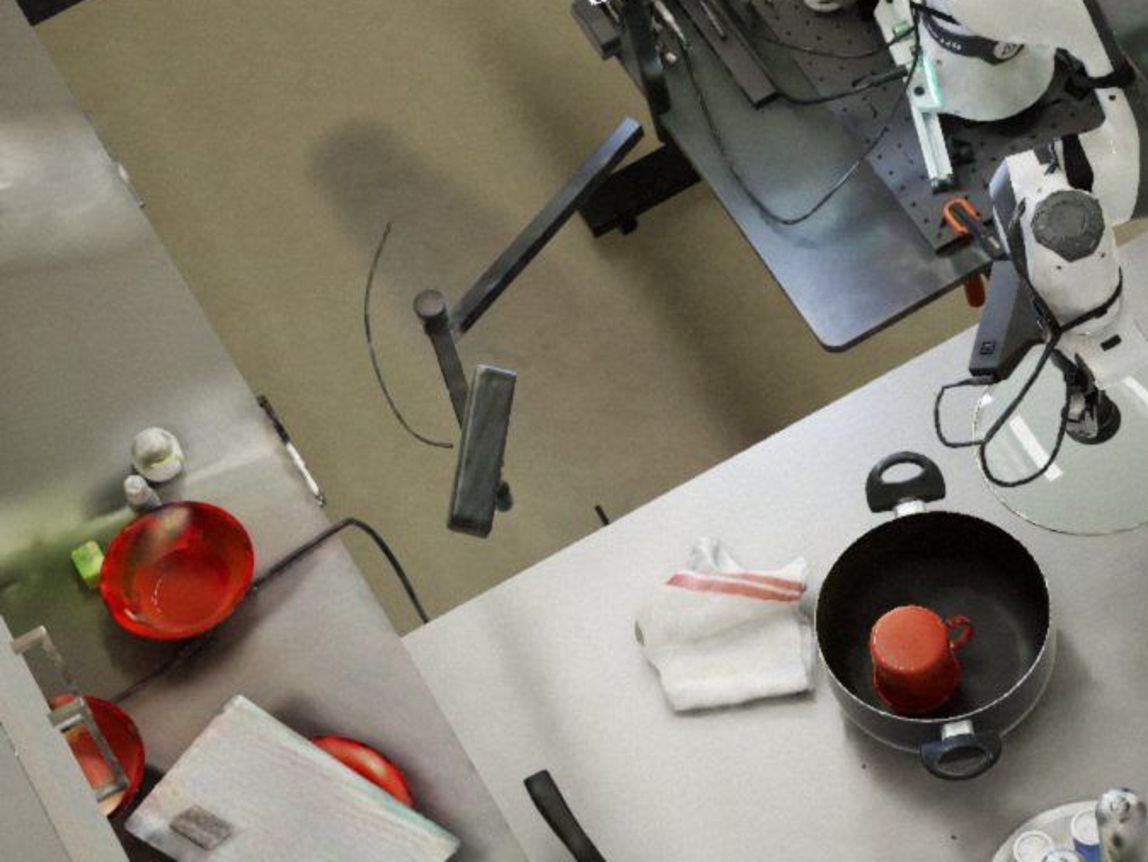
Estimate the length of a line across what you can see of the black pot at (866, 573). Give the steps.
Physical size ≈ 25.6 cm
Opposite edges: (838, 556), (1043, 691)
Size in pixels = √((1043 − 838)² + (691 − 556)²) = 245 px
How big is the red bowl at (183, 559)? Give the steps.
Physical size ≈ 16.9 cm
Opposite edges: (105, 606), (248, 535)
Size in pixels = √((248 − 105)² + (606 − 535)²) = 160 px
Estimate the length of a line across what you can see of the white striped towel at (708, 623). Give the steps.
Physical size ≈ 18.1 cm
Opposite edges: (635, 627), (807, 618)
Size in pixels = √((807 − 635)² + (627 − 618)²) = 172 px
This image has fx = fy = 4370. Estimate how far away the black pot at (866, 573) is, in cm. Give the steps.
Distance from the camera = focal length × physical size ÷ size in pixels = 4370 × 25.6 ÷ 245 = 456.6 cm
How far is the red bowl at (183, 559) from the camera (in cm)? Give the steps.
Distance from the camera = focal length × physical size ÷ size in pixels = 4370 × 16.9 ÷ 160 = 461.6 cm
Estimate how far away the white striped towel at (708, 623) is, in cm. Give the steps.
Distance from the camera = focal length × physical size ÷ size in pixels = 4370 × 18.1 ÷ 172 = 459.9 cm
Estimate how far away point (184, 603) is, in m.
4.71
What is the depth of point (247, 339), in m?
5.99
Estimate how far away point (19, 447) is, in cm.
484.8
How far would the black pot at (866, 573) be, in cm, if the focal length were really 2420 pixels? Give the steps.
Distance from the camera = focal length × physical size ÷ size in pixels = 2420 × 25.6 ÷ 245 = 252.9 cm
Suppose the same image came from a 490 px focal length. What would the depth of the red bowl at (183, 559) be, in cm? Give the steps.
Distance from the camera = focal length × physical size ÷ size in pixels = 490 × 16.9 ÷ 160 = 51.8 cm
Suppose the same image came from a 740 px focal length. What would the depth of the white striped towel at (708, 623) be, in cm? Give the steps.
Distance from the camera = focal length × physical size ÷ size in pixels = 740 × 18.1 ÷ 172 = 77.9 cm
